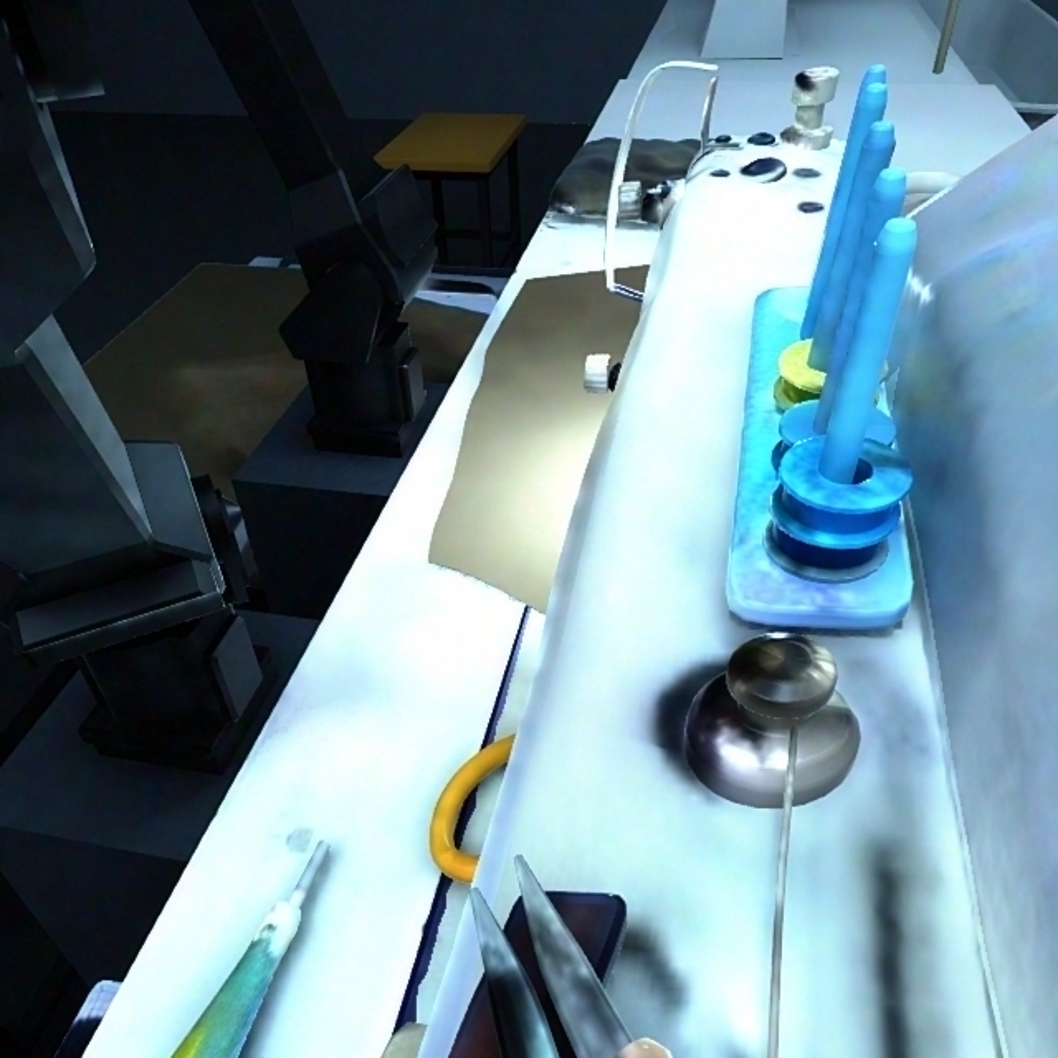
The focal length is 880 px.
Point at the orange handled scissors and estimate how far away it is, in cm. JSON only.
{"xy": [445, 855], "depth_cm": 34.1}
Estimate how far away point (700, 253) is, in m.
0.283
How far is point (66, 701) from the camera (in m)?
0.425
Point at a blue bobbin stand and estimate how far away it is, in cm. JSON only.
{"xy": [840, 283], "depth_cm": 17.9}
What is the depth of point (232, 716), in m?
0.385
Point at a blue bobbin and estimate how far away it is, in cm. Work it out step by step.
Position in the image: (797, 503)
Edge pixels: (778, 476), (900, 505)
Size in the image = √((900 − 778)² + (505 − 476)²) = 125 px
Actual size ≈ 2.2 cm
Depth = focal length × actual size ÷ size in the image = 880 × 2.2 ÷ 125 = 15.5 cm
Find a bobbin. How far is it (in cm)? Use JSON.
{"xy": [791, 562], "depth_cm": 15.5}
